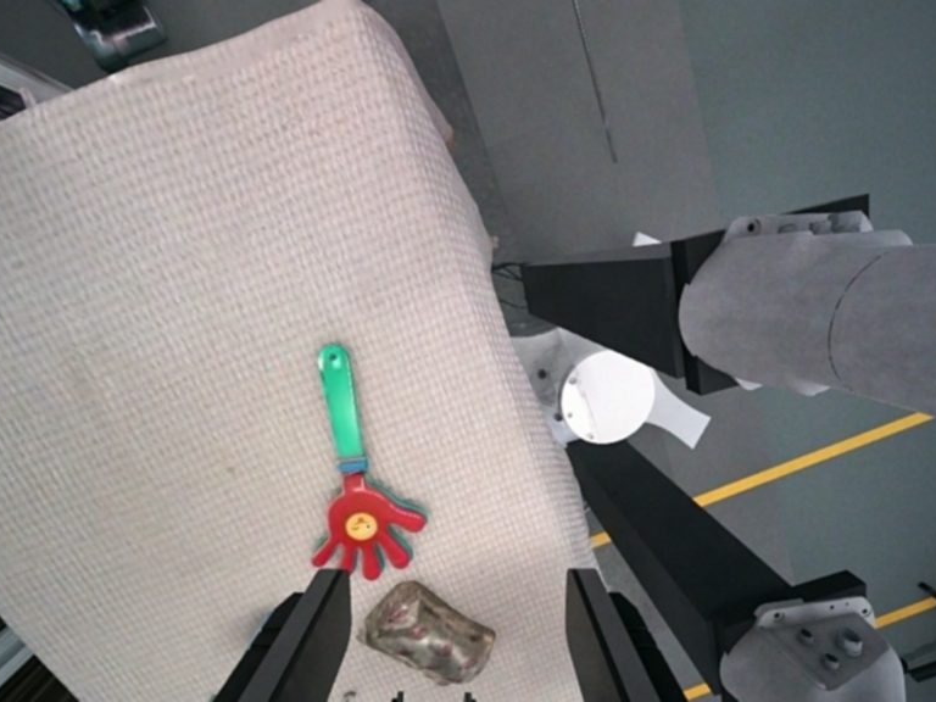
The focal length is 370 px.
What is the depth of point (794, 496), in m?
1.345
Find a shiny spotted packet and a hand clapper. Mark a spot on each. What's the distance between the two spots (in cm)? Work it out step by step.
Shiny spotted packet: at (421, 628), depth ≈ 42.3 cm
Hand clapper: at (357, 507), depth ≈ 40.0 cm
Gap across the image ≈ 16.0 cm
Depth gap = 42.3 - 40.0 = 2.3 cm
Distance = √(gap across the image² + depth gap²) = √(16.0² + 2.3²) = 16.2 cm
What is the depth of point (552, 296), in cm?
82.4
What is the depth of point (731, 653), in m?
0.495
